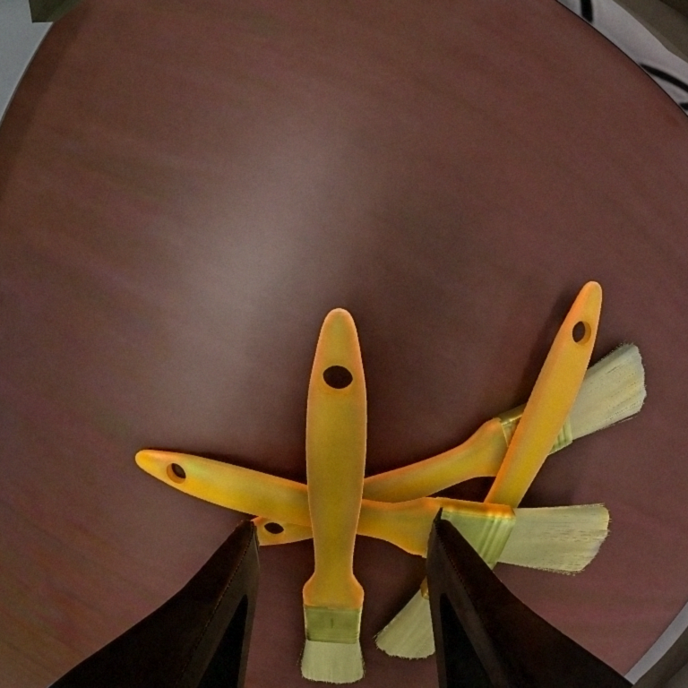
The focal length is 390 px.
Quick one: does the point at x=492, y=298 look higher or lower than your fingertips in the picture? Higher.
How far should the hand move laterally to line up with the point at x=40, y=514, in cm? 13.2 cm left.
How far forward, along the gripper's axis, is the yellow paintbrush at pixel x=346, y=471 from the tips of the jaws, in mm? ~12 mm.
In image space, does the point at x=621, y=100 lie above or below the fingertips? Above.
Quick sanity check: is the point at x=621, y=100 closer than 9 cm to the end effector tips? No.
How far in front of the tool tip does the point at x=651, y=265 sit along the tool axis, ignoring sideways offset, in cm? ~6.8 cm.
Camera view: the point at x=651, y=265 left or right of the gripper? Right.
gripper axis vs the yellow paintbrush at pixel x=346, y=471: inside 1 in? Yes.
